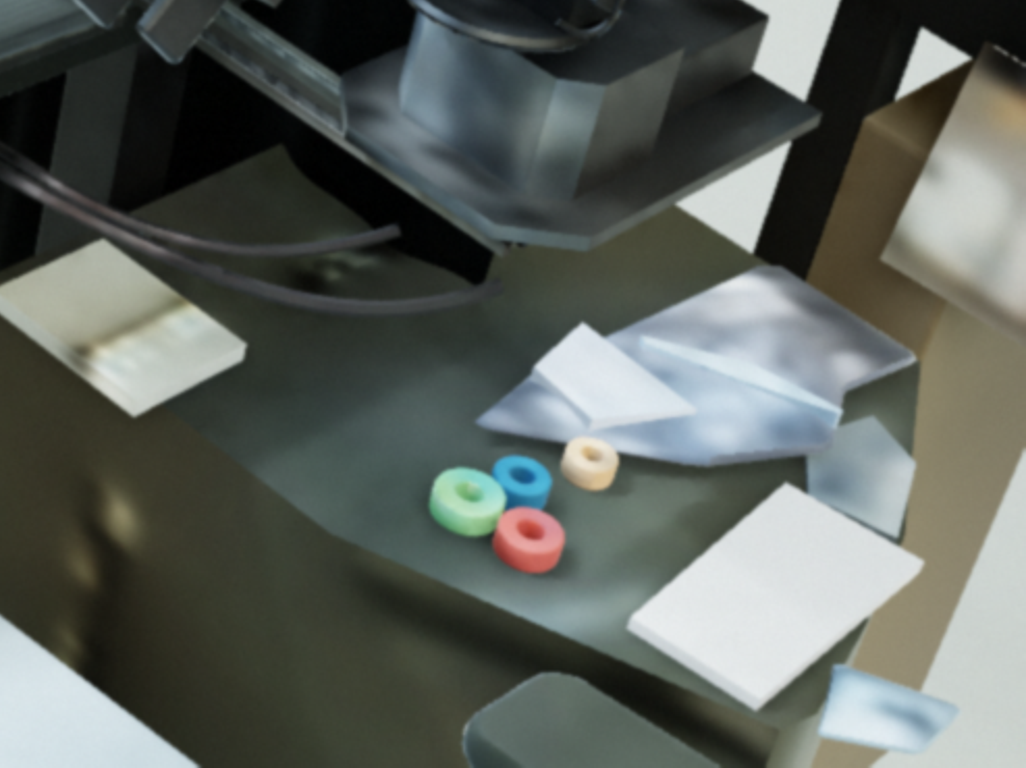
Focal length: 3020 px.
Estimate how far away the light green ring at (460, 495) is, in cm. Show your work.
Actual size ≈ 3.8 cm
Edge pixels: (432, 490), (502, 513)
Size in the image = √((502 - 432)² + (513 - 490)²) = 74 px
Depth = focal length · actual size / size in the image = 3020 · 3.8 / 74 = 155.1 cm
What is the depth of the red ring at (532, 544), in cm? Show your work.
Actual size ≈ 3.4 cm
Edge pixels: (496, 529), (560, 550)
Size in the image = √((560 - 496)² + (550 - 529)²) = 67 px
Depth = focal length · actual size / size in the image = 3020 · 3.4 / 67 = 153.3 cm
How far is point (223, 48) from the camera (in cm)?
147.3
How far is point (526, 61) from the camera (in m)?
1.35
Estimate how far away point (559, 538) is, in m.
1.54
